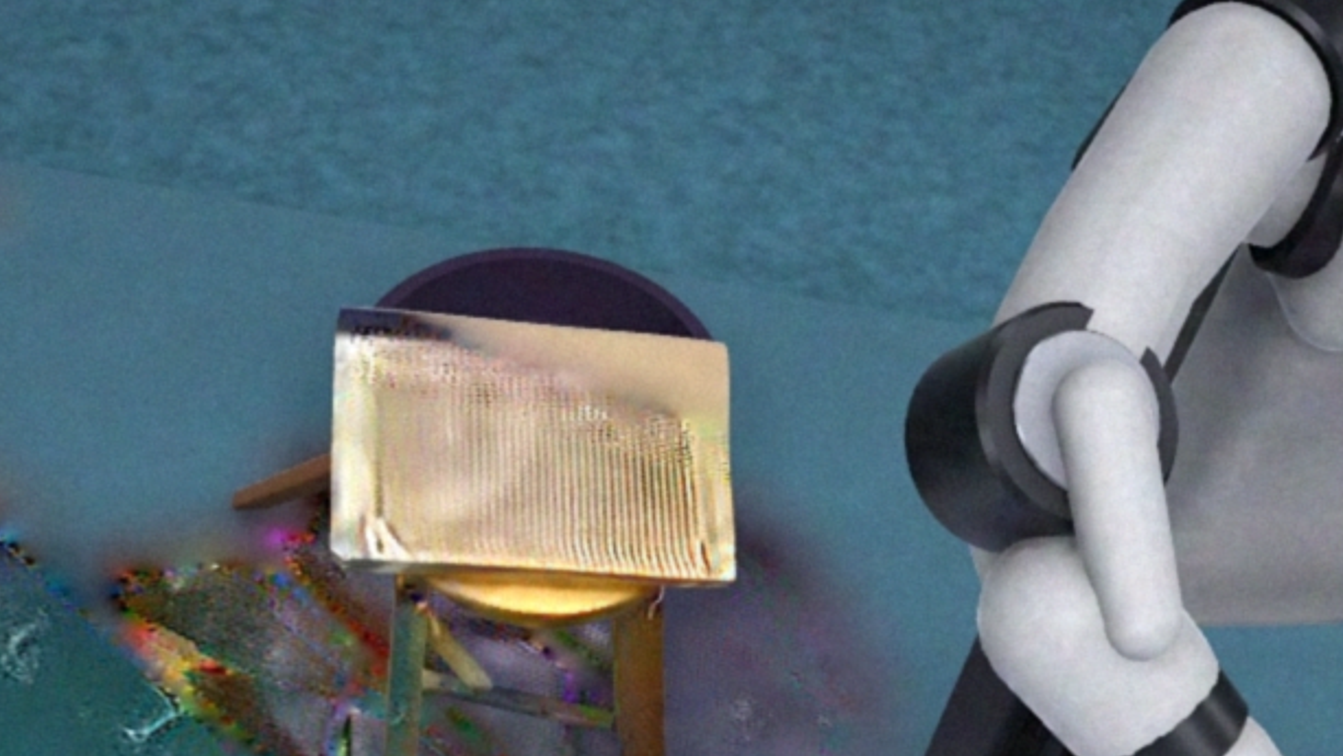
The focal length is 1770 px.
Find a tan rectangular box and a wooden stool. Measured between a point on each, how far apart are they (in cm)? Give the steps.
Tan rectangular box: pixel (467, 463), depth ≈ 148.6 cm
Wooden stool: pixel (592, 597), depth ≈ 146.4 cm
Offset in the image plane ≈ 15.4 cm
Depth offset = 148.6 - 146.4 = 2.2 cm
Total distance = sqrt(offset in the image plane^2 + depth offset^2) = sqrt(15.4^2 + 2.2^2) = 15.6 cm
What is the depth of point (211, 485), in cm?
219.7
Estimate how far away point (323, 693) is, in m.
2.037
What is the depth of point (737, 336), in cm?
247.2
